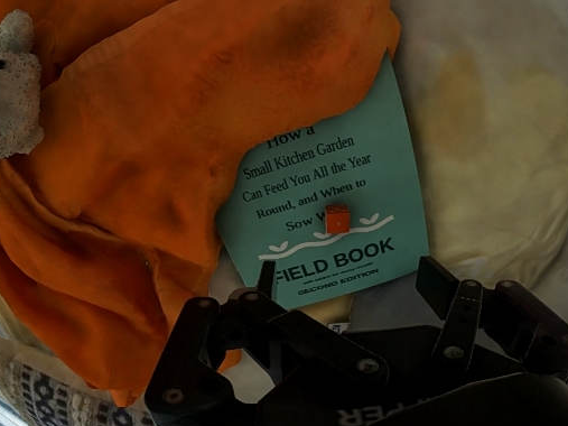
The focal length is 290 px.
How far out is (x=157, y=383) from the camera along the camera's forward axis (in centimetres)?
6.3

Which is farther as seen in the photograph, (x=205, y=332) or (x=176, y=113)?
(x=176, y=113)

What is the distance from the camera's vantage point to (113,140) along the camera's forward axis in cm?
15.2

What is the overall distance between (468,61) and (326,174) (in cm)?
14.3

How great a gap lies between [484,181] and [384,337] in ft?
0.637

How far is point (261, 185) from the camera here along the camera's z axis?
20.7 cm

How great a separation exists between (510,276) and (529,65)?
220 mm

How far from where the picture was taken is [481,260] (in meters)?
0.234

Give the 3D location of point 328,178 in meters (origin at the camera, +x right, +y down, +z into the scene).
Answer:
(0.032, -0.024, 0.204)

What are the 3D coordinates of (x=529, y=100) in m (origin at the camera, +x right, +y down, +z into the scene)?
(0.209, -0.094, 0.171)

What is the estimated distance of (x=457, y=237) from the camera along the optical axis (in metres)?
0.226

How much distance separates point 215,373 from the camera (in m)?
0.070

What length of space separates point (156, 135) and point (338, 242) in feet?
0.504

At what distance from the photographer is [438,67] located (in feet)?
0.547

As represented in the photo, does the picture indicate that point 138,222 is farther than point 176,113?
Yes

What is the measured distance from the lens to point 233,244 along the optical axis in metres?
0.228
